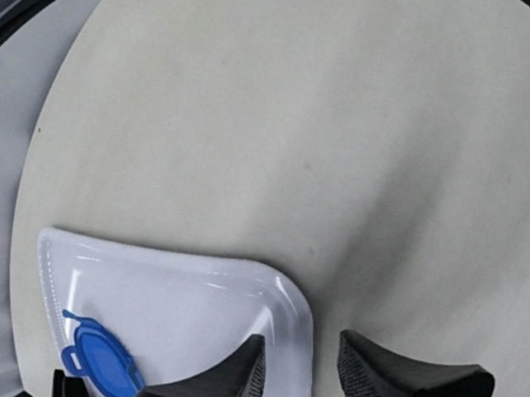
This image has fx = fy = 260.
Estimate the vertical offset, in the gripper's own frame, from the end-effector axis to the spot at pixel x=334, y=44.
a) up by 150 mm
b) down by 150 mm
Answer:
a)
Please find the distance between the blue lid and the gripper's fingertips.
a) 93 mm
b) 44 mm
c) 197 mm
Answer:
c)
I need the approach-axis distance from the fingertips to the spot at pixel x=190, y=272.
a) 21 mm
b) 37 mm
c) 66 mm
Answer:
a)
How far is the spot at pixel x=364, y=299 from my fingertips?
a) 4 mm
b) 38 mm
c) 9 mm
d) 18 mm
Answer:
b)
